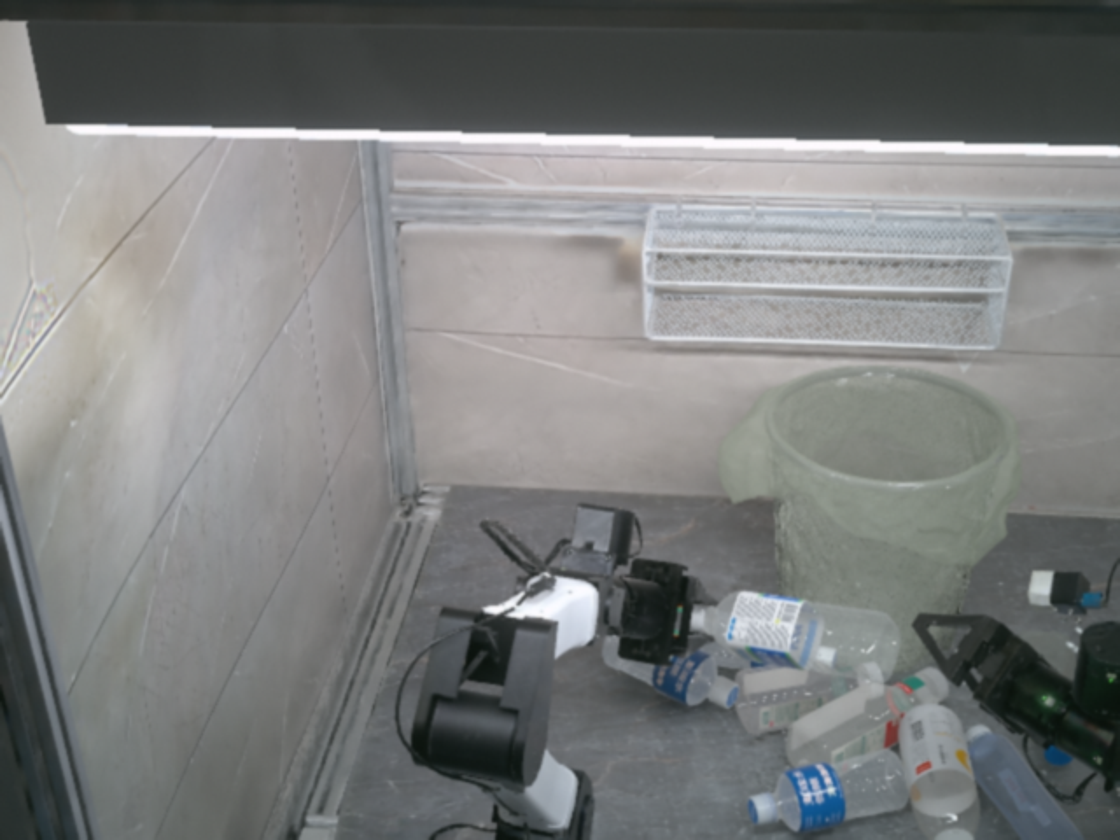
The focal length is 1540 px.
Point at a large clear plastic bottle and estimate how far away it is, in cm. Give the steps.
Location: (842, 629)
Opposite edges: (703, 617), (899, 650)
Size in the image = sqrt((899 - 703)^2 + (650 - 617)^2) = 199 px
Real size: about 20.4 cm
Depth = focal length * real size / size in the image = 1540 * 20.4 / 199 = 157.9 cm
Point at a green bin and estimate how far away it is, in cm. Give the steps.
Location: (889, 417)
Opposite edges: (757, 398), (978, 559)
Size in the image = sqrt((978 - 757)^2 + (559 - 398)^2) = 273 px
Real size: about 30.5 cm
Depth = focal length * real size / size in the image = 1540 * 30.5 / 273 = 172.1 cm
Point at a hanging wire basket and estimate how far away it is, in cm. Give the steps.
Location: (996, 254)
Opposite edges: (642, 279), (1011, 281)
Size in the image = sqrt((1011 - 642)^2 + (281 - 279)^2) = 369 px
Real size: about 45.3 cm
Depth = focal length * real size / size in the image = 1540 * 45.3 / 369 = 189.1 cm
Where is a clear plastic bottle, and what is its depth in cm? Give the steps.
Location: (872, 790)
Opposite edges: (777, 806), (906, 774)
Size in the image = sqrt((906 - 777)^2 + (806 - 774)^2) = 133 px
Real size: about 13.7 cm
Depth = focal length * real size / size in the image = 1540 * 13.7 / 133 = 158.6 cm
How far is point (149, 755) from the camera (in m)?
1.32
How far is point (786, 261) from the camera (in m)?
1.96
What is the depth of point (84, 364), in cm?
115.2
